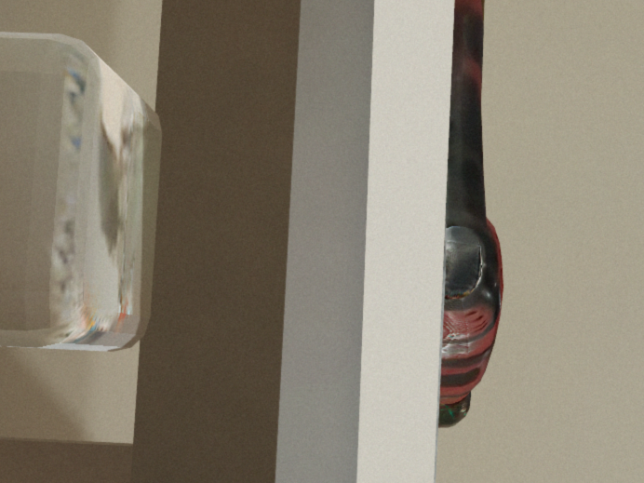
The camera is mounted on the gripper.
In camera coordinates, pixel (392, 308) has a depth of 260 millimetres.
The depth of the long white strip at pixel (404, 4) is 253 millimetres.
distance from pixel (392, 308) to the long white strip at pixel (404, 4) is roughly 64 millimetres
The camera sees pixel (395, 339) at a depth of 261 millimetres.
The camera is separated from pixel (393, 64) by 255 millimetres.
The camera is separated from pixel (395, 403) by 263 millimetres.
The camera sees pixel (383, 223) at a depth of 259 millimetres.
